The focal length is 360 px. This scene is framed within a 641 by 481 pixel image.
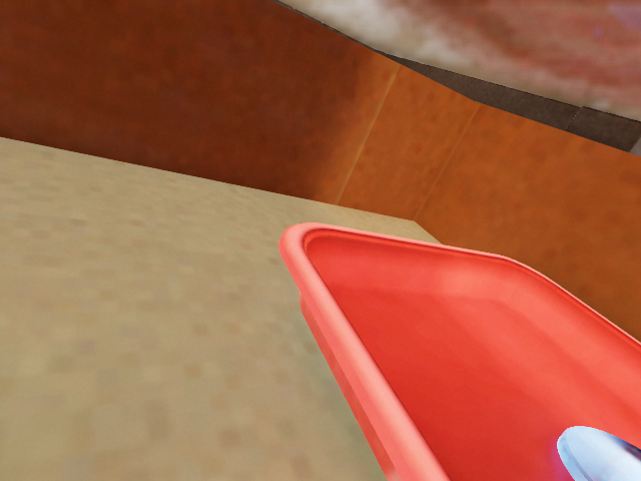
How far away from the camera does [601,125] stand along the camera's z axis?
0.29 meters

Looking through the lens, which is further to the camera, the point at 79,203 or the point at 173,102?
the point at 173,102

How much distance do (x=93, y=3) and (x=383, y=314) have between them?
224 millimetres

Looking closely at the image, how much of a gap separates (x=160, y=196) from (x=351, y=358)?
0.523 ft

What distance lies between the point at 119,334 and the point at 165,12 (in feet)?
0.59

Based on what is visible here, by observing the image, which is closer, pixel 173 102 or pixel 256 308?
pixel 256 308

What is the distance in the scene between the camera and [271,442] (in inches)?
4.23

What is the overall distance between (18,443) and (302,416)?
3.00 inches

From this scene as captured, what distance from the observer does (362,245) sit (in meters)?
0.20

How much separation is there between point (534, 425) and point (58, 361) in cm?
18.4

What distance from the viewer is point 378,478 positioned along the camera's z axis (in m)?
0.11

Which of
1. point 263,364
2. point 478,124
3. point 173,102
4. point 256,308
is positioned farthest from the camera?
point 478,124

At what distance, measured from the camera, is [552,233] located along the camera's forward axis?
0.885ft

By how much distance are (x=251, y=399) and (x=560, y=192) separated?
0.26 meters

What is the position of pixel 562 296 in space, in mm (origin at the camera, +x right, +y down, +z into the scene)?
(159, 37, 248)

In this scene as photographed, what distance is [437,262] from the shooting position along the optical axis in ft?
0.75

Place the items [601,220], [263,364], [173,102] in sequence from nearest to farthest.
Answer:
[263,364] → [173,102] → [601,220]

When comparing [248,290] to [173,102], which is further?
[173,102]

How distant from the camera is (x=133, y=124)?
0.732 ft

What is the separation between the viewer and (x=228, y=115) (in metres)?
0.24

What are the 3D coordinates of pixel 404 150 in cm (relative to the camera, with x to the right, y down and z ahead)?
(7.3, -7.9, 32.4)

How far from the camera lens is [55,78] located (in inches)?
7.65

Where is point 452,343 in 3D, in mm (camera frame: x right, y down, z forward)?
(68, 54, 193)
